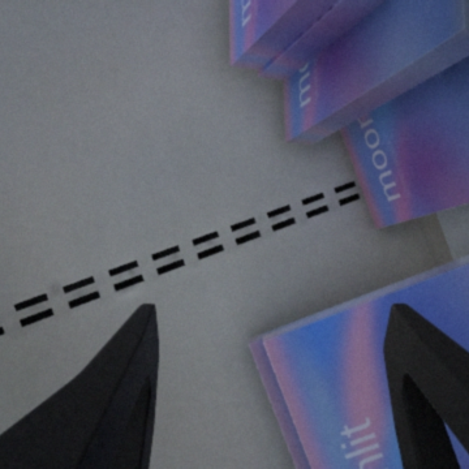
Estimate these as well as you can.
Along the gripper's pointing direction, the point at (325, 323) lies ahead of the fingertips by 126 millimetres.
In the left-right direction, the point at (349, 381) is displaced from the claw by 50 millimetres to the right.
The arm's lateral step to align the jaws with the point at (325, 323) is 38 millimetres to the right.
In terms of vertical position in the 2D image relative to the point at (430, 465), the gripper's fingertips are further up.
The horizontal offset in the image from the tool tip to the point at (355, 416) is 53 millimetres to the right.
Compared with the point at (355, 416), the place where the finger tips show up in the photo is higher.
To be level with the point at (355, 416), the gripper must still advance 97 millimetres.
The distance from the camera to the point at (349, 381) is 300 millimetres.
